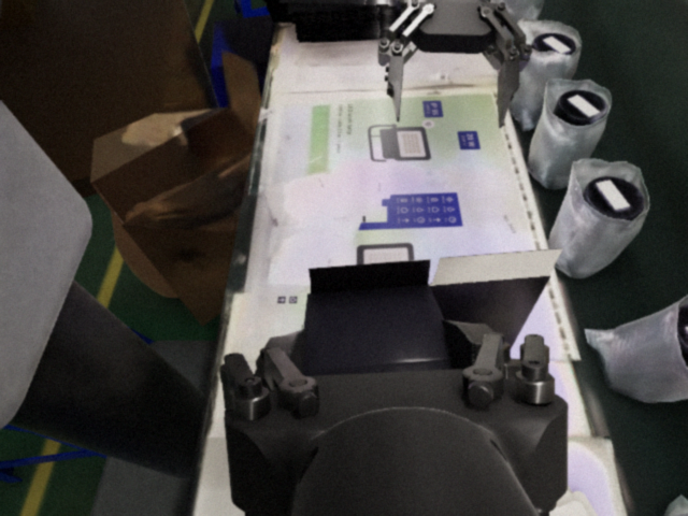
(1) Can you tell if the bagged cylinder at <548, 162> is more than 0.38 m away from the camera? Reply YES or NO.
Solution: YES
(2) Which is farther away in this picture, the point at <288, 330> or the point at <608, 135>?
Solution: the point at <608, 135>
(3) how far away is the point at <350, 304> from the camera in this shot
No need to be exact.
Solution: 0.25 m
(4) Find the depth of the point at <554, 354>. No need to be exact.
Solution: 0.50 m
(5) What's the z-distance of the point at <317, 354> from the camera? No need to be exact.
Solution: 0.21 m
